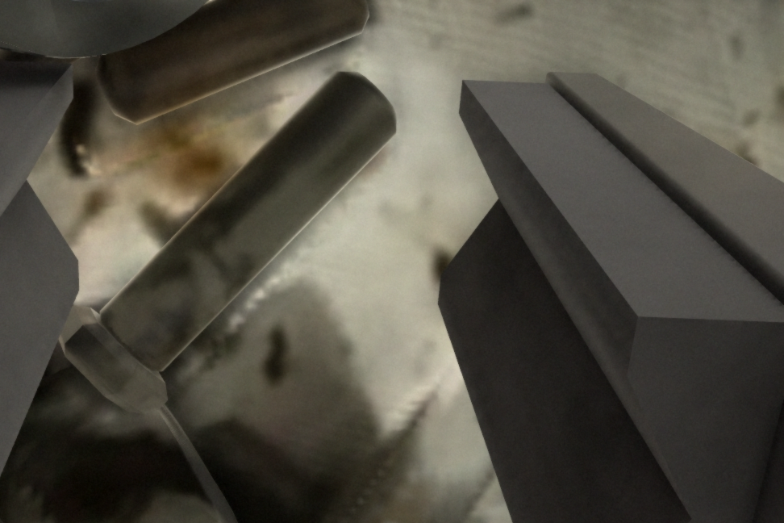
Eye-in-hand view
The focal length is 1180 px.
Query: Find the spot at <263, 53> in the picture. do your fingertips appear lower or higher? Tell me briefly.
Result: In the picture, the fingertips appear lower than the spot at <263, 53>.
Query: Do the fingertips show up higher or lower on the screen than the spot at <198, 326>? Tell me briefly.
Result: In the camera image, the fingertips appear higher than the spot at <198, 326>.
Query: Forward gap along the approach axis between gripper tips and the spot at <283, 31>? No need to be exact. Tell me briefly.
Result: Around 1 inch forward.
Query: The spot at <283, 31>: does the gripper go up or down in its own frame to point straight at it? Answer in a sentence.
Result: Move up.
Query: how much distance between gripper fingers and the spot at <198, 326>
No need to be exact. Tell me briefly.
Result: 1 inch, roughly.
